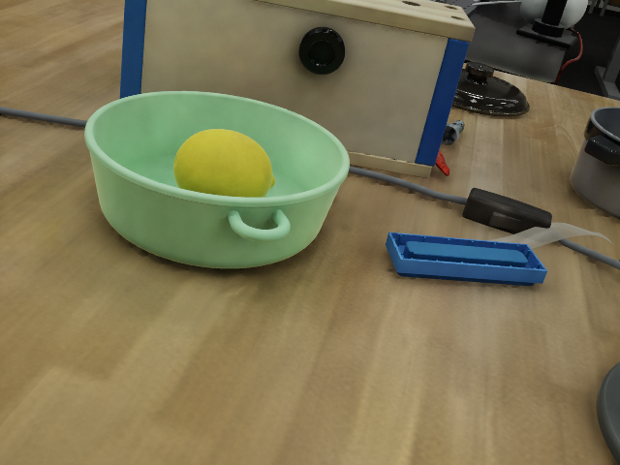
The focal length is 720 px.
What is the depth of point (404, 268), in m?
0.425
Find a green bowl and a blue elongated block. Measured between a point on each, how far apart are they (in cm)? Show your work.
Green bowl: at (178, 232), depth: about 37.9 cm
Blue elongated block: at (490, 255), depth: about 44.6 cm
Gap in the image plane: about 18.2 cm
Depth gap = 44.6 - 37.9 = 6.7 cm
Straight-line distance = sqrt(gap in the image plane^2 + depth gap^2) = sqrt(18.2^2 + 6.7^2) = 19.4 cm
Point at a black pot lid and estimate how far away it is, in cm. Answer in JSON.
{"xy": [477, 85], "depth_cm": 76.1}
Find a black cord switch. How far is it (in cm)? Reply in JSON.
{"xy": [515, 212], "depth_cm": 50.3}
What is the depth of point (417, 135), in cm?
55.0
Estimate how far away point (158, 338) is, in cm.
34.3
